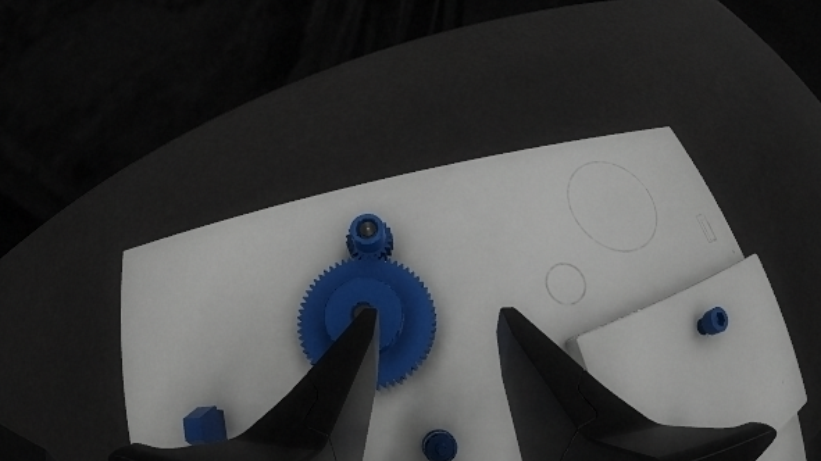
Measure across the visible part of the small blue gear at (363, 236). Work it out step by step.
Real size: about 2.3 cm
Edges: (346, 235), (393, 238)
Size in pixels = sqrt((393 - 346)^2 + (238 - 235)^2) = 47 px
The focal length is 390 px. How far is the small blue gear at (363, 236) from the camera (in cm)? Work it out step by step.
Distance from the camera = focal length * real size / size in pixels = 390 * 2.3 / 47 = 19.1 cm
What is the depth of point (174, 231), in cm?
20.7
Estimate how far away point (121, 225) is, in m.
0.210
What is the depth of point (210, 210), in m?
0.213
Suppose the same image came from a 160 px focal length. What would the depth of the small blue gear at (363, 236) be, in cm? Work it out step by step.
Distance from the camera = focal length * real size / size in pixels = 160 * 2.3 / 47 = 7.8 cm
